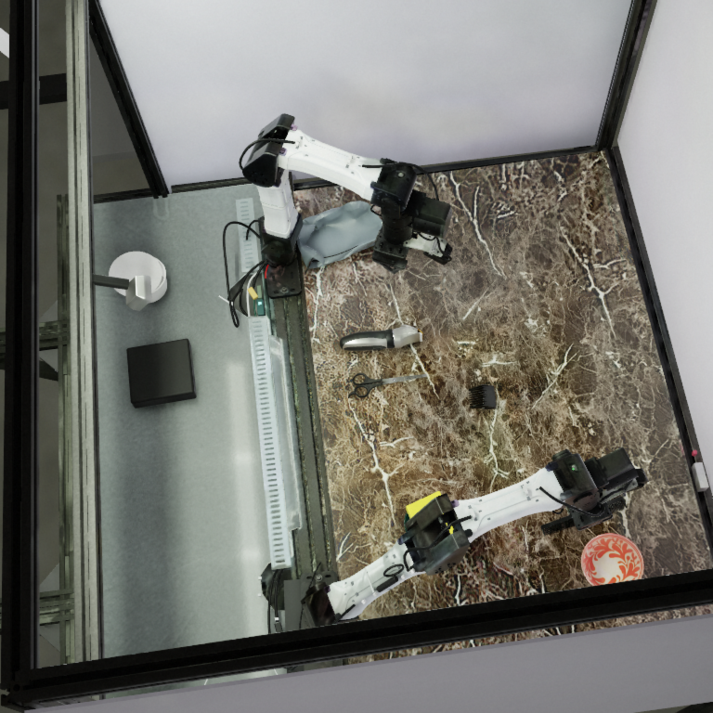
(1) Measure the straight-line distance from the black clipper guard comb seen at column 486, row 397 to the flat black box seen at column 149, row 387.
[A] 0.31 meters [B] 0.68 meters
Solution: B
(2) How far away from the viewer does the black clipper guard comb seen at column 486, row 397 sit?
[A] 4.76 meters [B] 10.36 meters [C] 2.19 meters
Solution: C
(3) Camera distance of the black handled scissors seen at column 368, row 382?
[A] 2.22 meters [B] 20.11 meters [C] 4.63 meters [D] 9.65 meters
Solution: A
